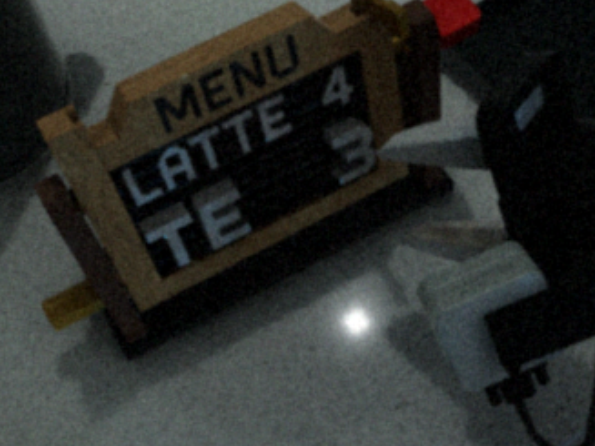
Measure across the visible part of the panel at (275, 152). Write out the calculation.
Physical size ~ 13.1 cm
Edge pixels: (134, 223), (365, 108)
Size in pixels = sqrt((365 - 134)**2 + (223 - 108)**2) = 258 px
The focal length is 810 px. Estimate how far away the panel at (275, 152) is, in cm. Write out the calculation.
Depth = focal length * physical size / size in pixels = 810 * 13.1 / 258 = 41.1 cm
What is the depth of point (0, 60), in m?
0.46
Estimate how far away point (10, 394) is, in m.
0.46
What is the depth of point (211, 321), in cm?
46.6
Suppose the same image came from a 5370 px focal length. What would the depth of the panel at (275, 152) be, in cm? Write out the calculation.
Depth = focal length * physical size / size in pixels = 5370 * 13.1 / 258 = 272.7 cm
